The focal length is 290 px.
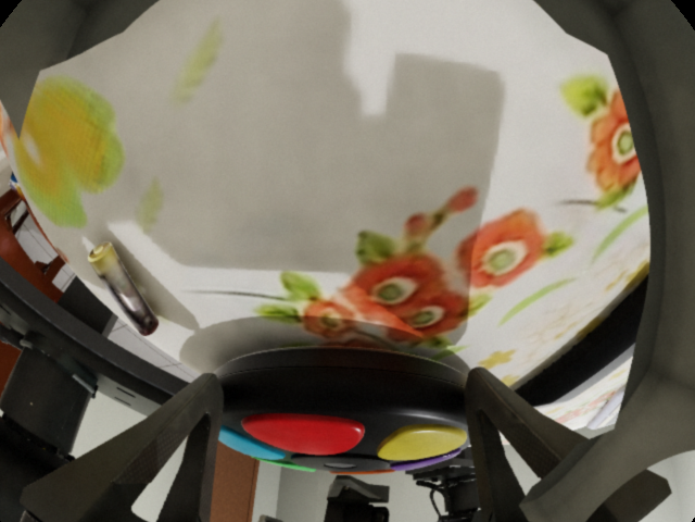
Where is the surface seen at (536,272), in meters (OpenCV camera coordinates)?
(0.060, 0.003, 0.080)

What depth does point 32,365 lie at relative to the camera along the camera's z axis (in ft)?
0.305

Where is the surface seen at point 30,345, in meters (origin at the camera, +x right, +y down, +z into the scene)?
(-0.194, 0.048, 0.097)

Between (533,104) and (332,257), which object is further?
(332,257)

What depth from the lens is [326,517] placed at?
0.227m

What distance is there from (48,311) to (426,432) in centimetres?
21.9

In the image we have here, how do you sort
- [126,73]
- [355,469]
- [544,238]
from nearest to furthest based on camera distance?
[126,73], [544,238], [355,469]

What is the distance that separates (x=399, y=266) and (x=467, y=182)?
3.0 centimetres

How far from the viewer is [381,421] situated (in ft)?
0.303

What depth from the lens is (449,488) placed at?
34.3 cm

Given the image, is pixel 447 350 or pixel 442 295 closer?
pixel 442 295

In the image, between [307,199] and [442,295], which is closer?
[307,199]

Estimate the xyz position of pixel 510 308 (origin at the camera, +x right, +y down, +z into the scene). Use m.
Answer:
(0.058, 0.016, 0.091)

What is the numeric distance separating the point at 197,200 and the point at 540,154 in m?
0.085

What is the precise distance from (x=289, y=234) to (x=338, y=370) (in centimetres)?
4.8

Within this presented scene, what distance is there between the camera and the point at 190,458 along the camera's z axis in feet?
0.242

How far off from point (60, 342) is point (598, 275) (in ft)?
0.901

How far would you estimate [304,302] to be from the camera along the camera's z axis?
9.2cm

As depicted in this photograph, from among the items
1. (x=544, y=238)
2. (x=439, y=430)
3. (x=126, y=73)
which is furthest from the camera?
(x=439, y=430)

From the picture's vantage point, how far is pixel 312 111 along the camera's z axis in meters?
0.053

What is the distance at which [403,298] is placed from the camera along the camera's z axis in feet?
0.292

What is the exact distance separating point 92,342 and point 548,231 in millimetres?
230

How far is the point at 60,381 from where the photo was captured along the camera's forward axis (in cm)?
10.5
